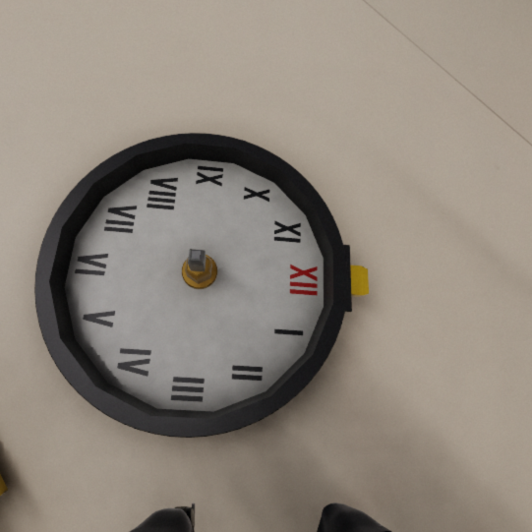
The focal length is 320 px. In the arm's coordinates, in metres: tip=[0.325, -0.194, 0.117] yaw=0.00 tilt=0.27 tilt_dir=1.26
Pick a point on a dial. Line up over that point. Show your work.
Dial: pixel (174, 268)
Where the gripper would land: (241, 442)
Error right in the image ~ -0.024 m
Error up in the image ~ 0.057 m
Image right, in the arm's axes = (cos(yaw), sin(yaw)) = (cos(0.00), sin(0.00)) = (1.000, 0.000)
Image up, in the arm's axes = (-sin(yaw), cos(yaw)) = (0.000, 1.000)
Move = error right * image right + error up * image up = -0.024 * (1.000, 0.000) + 0.057 * (0.000, 1.000) = (-0.024, 0.057) m
Target = tip + move = (0.325, -0.194) + (-0.024, 0.057) = (0.301, -0.137) m
Length of the move = sqrt((-0.024)**2 + 0.057**2) = 0.062 m
Lined up before the move (within 0.02 m)? 0.062 >= 0.02, so no
